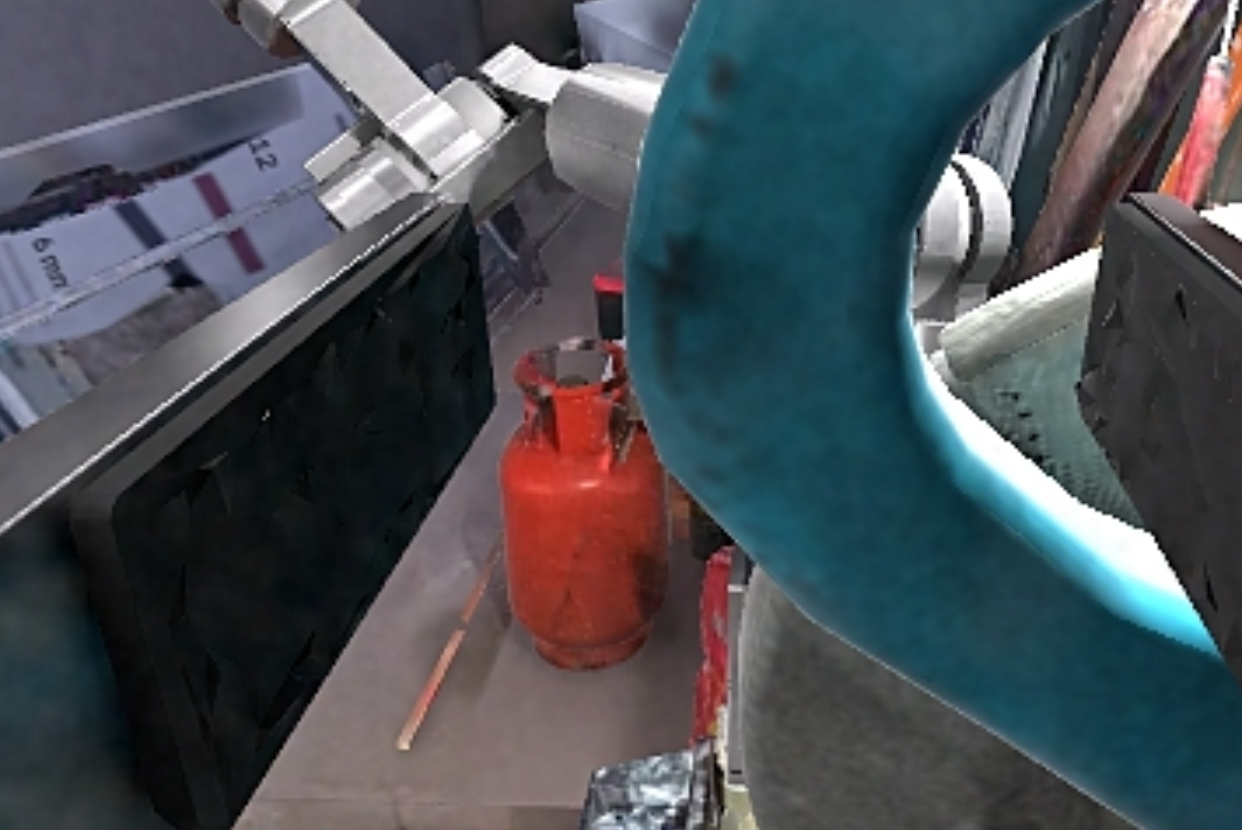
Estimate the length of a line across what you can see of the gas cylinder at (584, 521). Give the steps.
Physical span ≈ 59.8 cm
Opposite edges: (569, 340), (597, 668)
Span in the image = √((597 − 569)² + (668 − 340)²) = 329 px
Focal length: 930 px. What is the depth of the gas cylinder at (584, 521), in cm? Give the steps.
Distance = focal length × physical span ÷ span in the image = 930 × 59.8 ÷ 329 = 169.0 cm
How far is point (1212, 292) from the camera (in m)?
0.066
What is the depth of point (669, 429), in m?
0.110
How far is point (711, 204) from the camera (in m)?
0.098
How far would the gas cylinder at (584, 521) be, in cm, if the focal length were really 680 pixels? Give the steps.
Distance = focal length × physical span ÷ span in the image = 680 × 59.8 ÷ 329 = 123.6 cm
